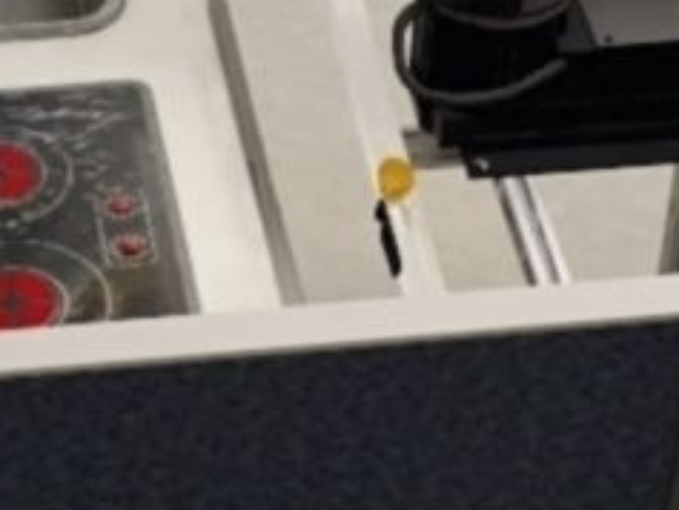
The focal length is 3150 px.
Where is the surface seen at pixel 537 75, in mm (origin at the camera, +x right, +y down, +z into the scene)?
(114, -103, 1817)

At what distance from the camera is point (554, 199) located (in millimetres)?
2916

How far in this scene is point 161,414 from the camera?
1368mm

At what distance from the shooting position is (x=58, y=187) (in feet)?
5.990

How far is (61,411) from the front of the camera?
1.355 meters

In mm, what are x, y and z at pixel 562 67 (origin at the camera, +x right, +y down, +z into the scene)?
(130, -109, 1831)

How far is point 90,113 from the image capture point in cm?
188.0

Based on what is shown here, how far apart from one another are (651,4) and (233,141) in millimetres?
260

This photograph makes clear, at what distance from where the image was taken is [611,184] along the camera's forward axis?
2.936 meters

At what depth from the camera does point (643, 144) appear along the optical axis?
73.93 inches

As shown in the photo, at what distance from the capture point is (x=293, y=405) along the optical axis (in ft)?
4.525

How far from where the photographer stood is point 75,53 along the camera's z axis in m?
1.930

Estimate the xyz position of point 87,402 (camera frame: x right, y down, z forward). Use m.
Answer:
(-0.109, 0.064, 1.354)
